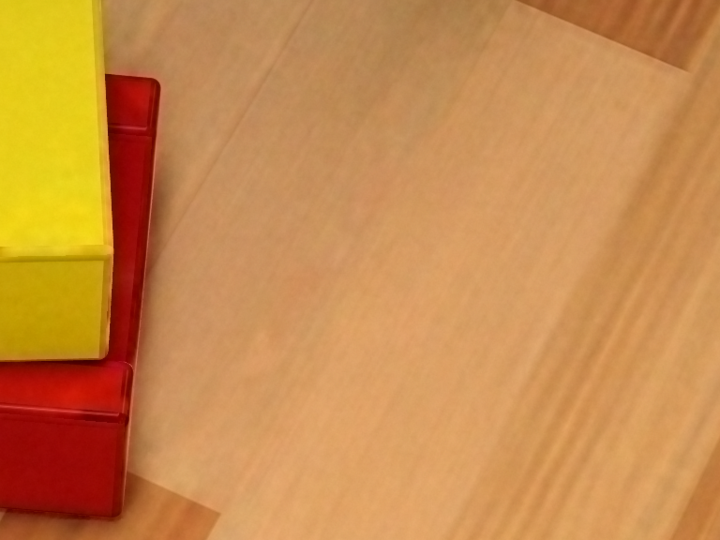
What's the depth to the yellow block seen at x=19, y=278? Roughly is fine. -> Around 51 cm.
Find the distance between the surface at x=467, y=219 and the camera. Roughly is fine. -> Around 58 cm.
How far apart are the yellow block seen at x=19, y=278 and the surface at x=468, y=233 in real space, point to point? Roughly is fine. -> Around 10 cm.
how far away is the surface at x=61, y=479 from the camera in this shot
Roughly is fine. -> Around 54 cm.
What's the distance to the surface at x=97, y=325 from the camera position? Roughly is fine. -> Around 52 cm.
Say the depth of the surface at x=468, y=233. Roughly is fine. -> Around 58 cm.
